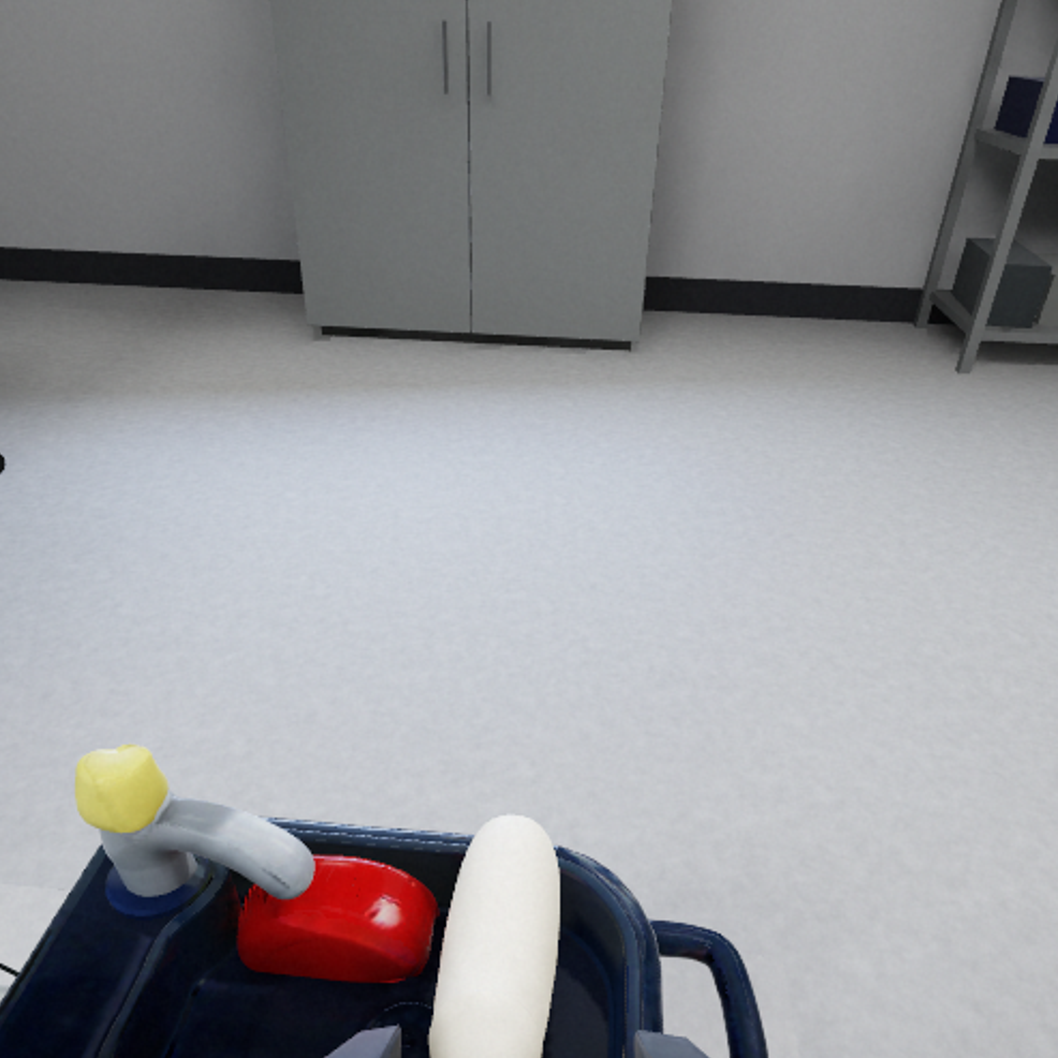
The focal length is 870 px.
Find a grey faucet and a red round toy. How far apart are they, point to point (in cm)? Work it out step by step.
Grey faucet: at (129, 833), depth ≈ 24.6 cm
Red round toy: at (380, 926), depth ≈ 26.3 cm
Difference in the image plane ≈ 7.6 cm
Depth difference = 26.3 - 24.6 = 1.7 cm
Total distance = √(difference in the image plane² + depth difference²) = √(7.6² + 1.7²) = 7.8 cm
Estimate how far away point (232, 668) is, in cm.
120.5
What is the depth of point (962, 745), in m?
1.108
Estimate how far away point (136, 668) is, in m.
1.201
